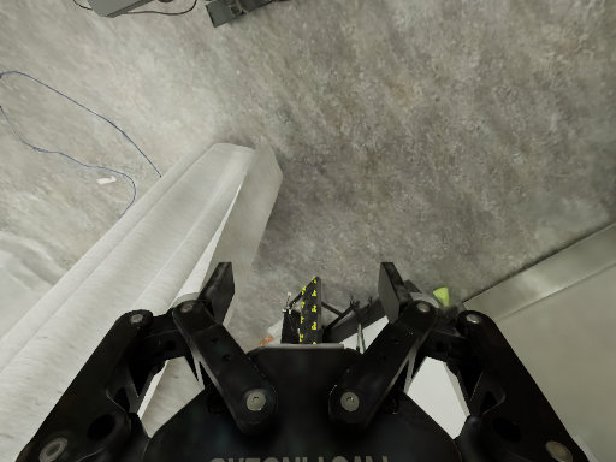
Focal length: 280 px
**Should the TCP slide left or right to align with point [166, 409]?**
Left

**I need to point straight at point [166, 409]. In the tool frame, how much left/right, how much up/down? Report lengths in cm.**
Left: 21.2 centimetres; down: 32.7 centimetres

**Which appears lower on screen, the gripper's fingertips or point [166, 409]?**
Point [166, 409]

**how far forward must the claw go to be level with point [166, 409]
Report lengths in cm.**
11.8 centimetres

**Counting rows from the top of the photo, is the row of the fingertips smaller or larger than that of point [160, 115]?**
Larger

